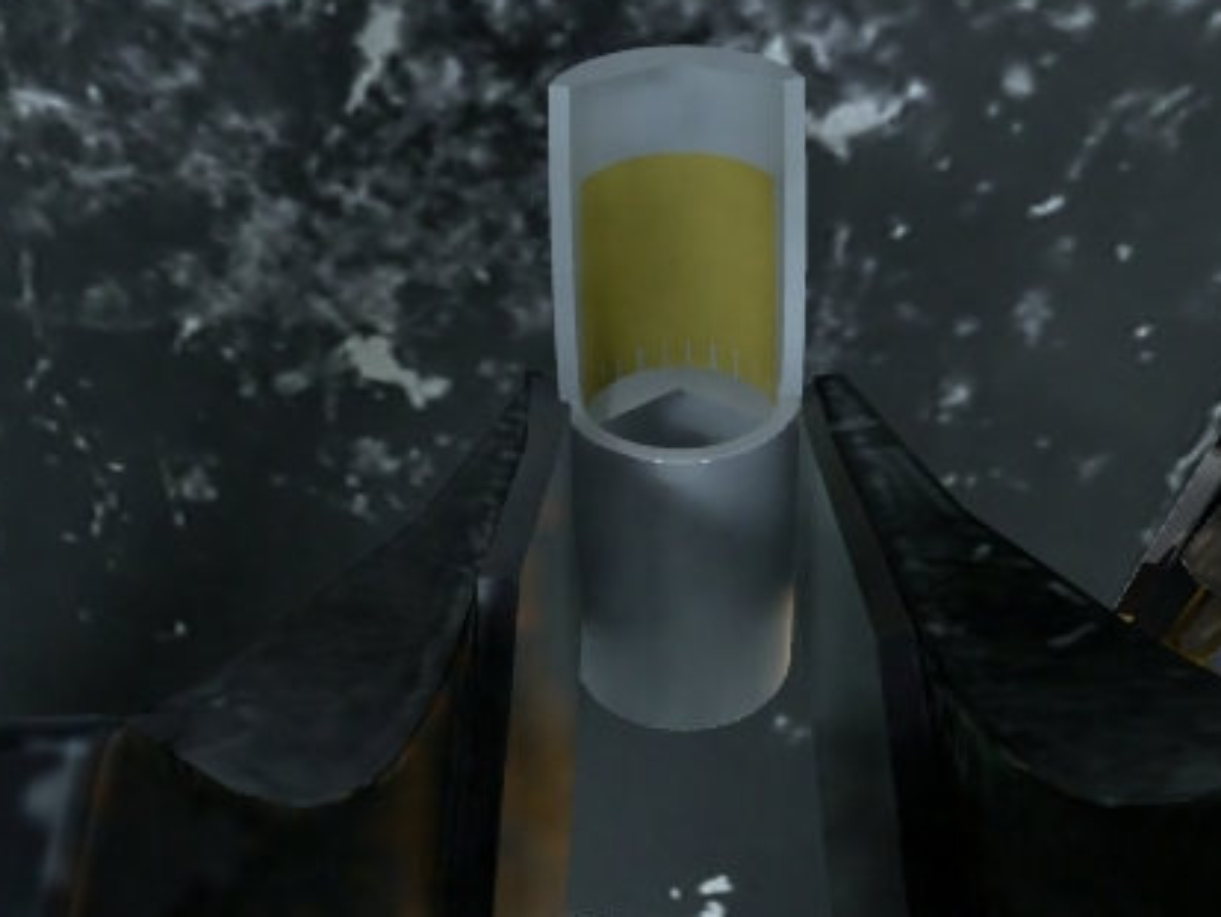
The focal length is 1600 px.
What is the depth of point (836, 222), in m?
0.217
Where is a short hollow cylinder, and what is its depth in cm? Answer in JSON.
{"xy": [724, 160], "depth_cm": 13.4}
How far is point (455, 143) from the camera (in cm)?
21.0
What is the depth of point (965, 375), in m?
0.230
